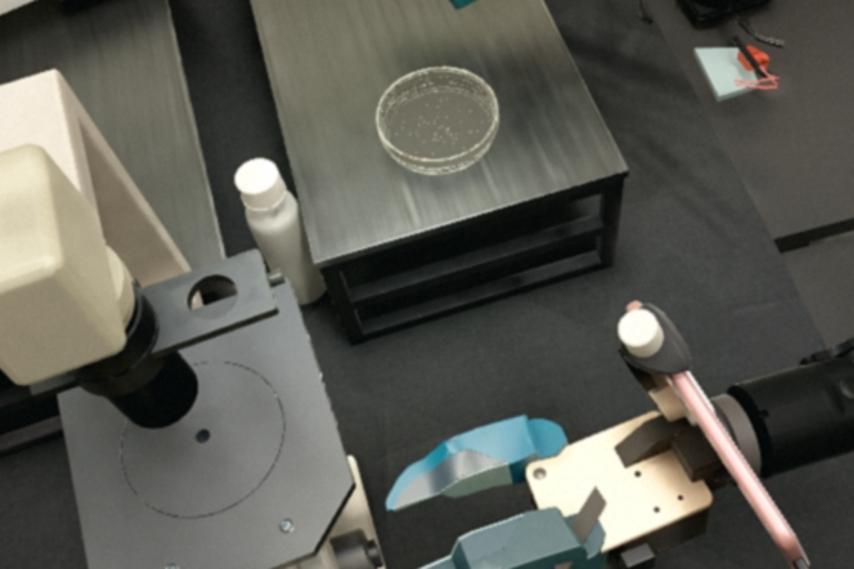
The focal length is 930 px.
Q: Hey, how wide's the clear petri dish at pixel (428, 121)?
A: About 10.0cm, judging by the image.
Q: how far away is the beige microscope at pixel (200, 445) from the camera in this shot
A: The beige microscope at pixel (200, 445) sits about 61.6cm away.
